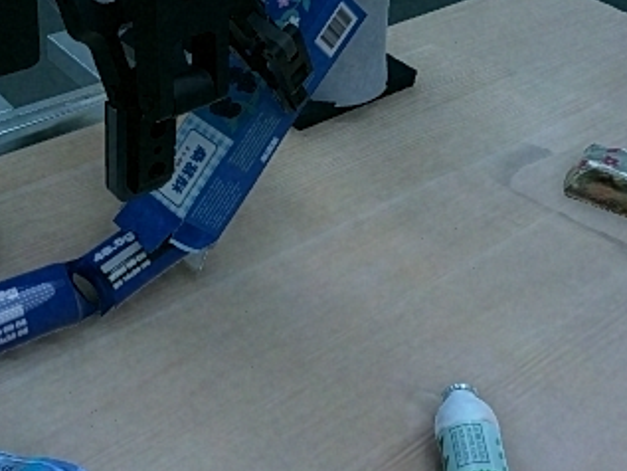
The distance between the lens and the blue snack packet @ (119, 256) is 25.8 inches.
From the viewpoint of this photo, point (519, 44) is 43.5 inches away.
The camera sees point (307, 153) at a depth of 34.2 inches.
